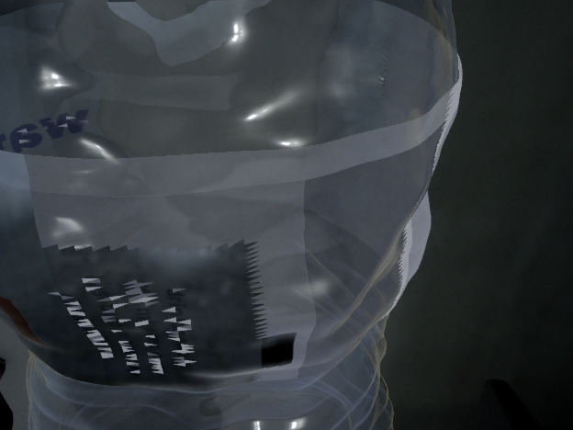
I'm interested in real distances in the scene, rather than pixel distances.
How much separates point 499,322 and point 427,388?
0.128ft

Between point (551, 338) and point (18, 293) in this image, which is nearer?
point (18, 293)

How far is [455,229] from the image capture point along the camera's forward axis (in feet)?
0.526

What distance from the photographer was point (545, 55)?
0.416 ft

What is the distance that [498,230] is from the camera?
161mm

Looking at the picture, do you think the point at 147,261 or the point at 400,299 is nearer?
the point at 147,261

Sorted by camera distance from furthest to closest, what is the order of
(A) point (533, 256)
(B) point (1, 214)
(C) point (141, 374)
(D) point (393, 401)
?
(D) point (393, 401) > (A) point (533, 256) > (C) point (141, 374) > (B) point (1, 214)

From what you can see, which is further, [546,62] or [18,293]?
[546,62]

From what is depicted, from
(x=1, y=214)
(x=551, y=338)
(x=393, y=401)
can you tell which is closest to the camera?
(x=1, y=214)

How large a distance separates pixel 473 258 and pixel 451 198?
0.024m

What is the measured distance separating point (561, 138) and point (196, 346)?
94 millimetres

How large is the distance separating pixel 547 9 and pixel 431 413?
0.150 meters

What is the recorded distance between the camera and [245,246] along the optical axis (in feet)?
0.287

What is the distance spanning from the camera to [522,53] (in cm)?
12.6

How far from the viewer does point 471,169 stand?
0.147 meters

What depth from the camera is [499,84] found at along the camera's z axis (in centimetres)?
13.1

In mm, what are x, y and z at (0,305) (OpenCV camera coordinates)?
(-47, 15, 103)

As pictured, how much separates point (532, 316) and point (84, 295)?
0.139m

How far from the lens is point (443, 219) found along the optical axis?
0.158 meters

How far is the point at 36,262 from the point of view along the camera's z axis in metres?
0.089

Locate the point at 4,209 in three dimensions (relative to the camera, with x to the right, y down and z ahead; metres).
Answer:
(-0.038, -0.001, 0.085)

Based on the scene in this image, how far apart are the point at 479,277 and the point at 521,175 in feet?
0.119

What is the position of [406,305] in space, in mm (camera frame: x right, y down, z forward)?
(34, 26, 181)
